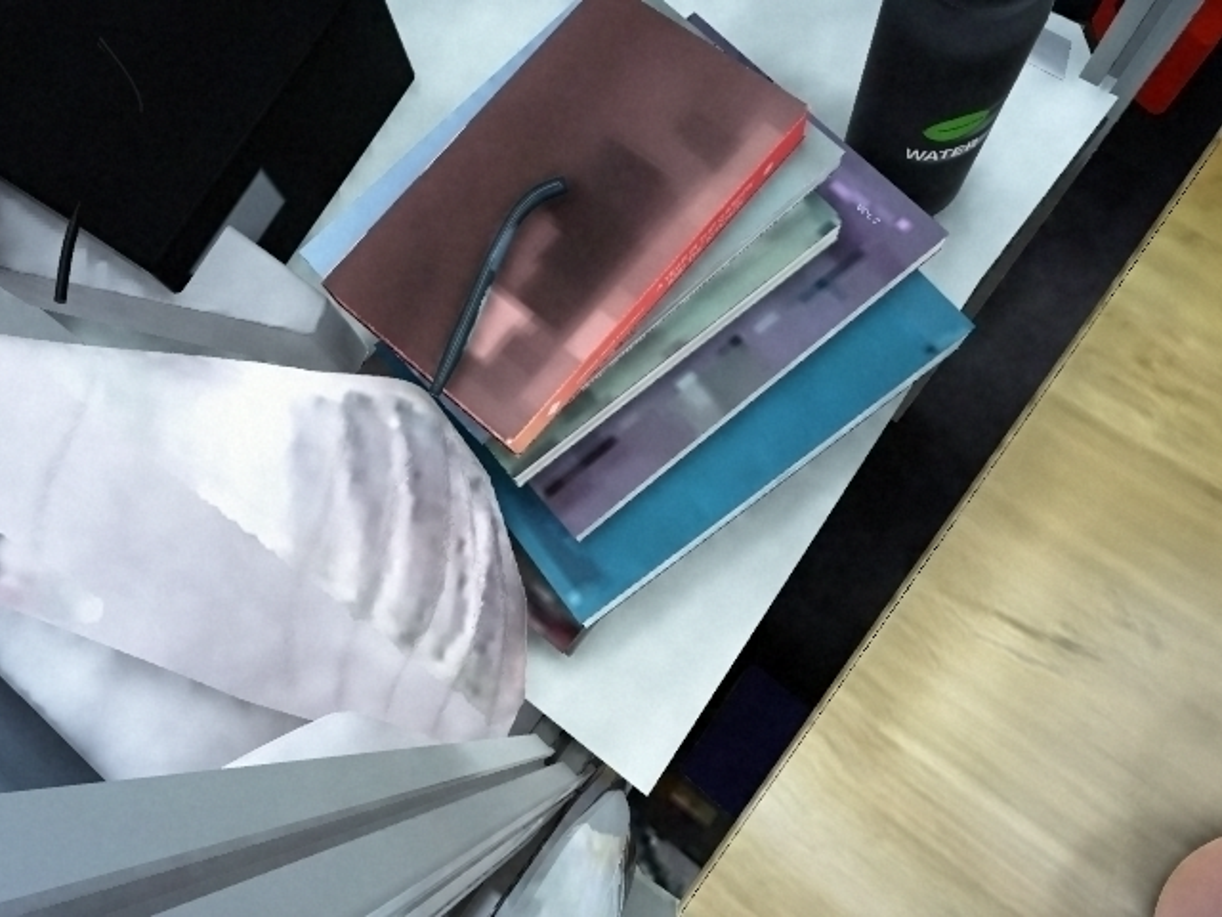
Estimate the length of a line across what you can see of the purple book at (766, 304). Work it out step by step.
Real size ≈ 27.2 cm
Opposite edges: (569, 534), (880, 173)
Size in the image = √((880 - 569)² + (534 - 173)²) = 476 px
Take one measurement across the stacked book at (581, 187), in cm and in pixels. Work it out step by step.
Real size ≈ 23.3 cm
Opposite edges: (417, 372), (710, 44)
Size in the image = √((710 - 417)² + (372 - 44)²) = 440 px
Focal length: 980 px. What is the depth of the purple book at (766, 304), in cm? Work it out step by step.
Distance = focal length · real size / size in the image = 980 · 27.2 / 476 = 56.0 cm
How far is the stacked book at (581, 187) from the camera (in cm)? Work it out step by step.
Distance = focal length · real size / size in the image = 980 · 23.3 / 440 = 51.9 cm
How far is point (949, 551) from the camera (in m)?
0.538
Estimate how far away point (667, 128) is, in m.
0.508
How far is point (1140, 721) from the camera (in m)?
0.501
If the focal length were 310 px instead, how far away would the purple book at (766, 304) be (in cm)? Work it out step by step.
Distance = focal length · real size / size in the image = 310 · 27.2 / 476 = 17.7 cm
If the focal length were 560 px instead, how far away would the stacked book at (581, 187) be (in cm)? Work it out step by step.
Distance = focal length · real size / size in the image = 560 · 23.3 / 440 = 29.7 cm
